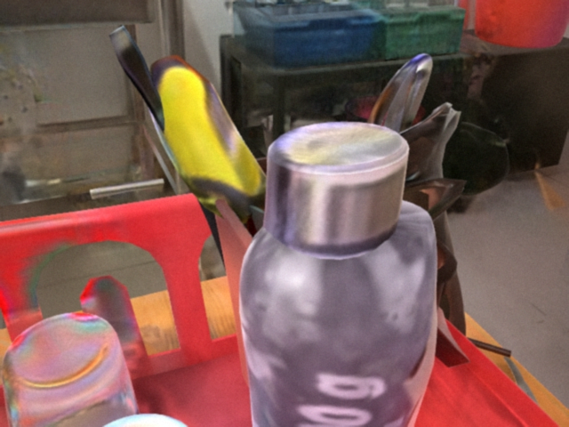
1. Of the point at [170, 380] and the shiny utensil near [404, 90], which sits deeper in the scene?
I think the point at [170, 380].
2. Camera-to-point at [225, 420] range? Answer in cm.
Maybe 35.0 cm.
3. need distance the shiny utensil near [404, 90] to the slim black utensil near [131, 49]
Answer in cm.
~13.6 cm
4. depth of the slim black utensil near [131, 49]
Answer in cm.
It's roughly 27.9 cm from the lens.
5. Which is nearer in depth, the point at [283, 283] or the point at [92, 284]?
It looks like the point at [283, 283] is nearer.
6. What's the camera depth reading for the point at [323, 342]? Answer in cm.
Around 16.9 cm.
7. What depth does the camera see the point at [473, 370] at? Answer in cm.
I'd say 24.4 cm.
